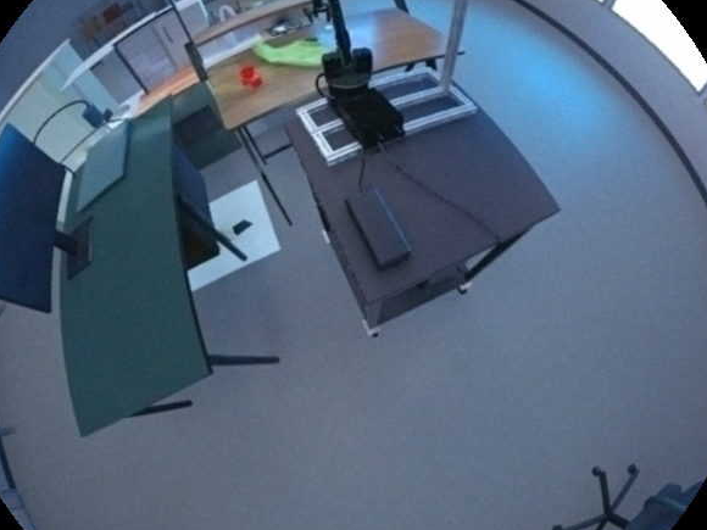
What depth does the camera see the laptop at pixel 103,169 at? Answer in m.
0.725
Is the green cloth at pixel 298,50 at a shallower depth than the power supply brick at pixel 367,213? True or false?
false
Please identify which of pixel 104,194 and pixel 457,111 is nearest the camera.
pixel 457,111
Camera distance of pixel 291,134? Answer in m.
0.589
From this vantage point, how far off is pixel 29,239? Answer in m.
0.422
